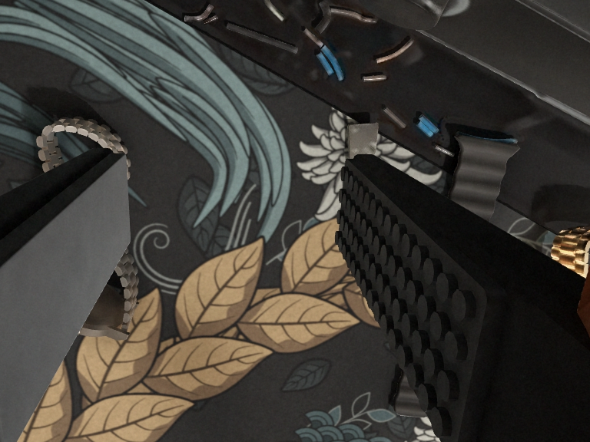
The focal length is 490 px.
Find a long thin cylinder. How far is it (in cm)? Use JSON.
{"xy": [248, 33], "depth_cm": 18.7}
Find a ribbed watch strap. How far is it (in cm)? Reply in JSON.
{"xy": [470, 174], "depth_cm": 20.6}
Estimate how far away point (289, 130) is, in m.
0.197
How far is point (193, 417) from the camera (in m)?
0.224
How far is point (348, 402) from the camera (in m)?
0.231
